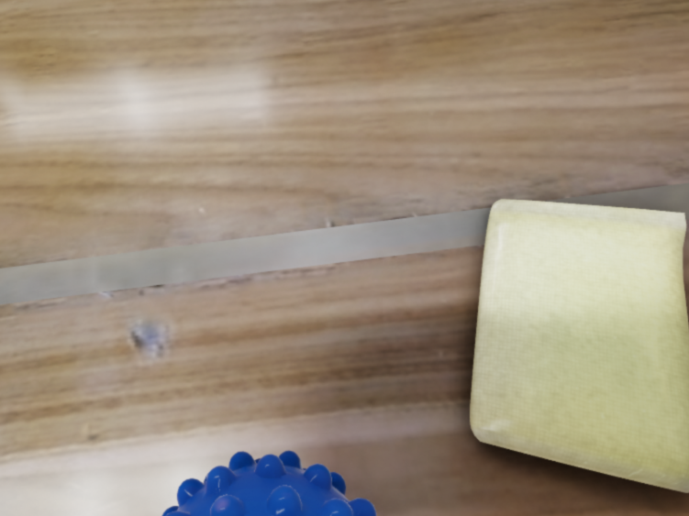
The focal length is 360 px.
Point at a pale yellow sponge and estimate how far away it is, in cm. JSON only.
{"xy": [622, 392], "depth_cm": 13.5}
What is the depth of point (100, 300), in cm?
17.1
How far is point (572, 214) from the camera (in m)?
0.16
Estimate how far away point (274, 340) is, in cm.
16.4
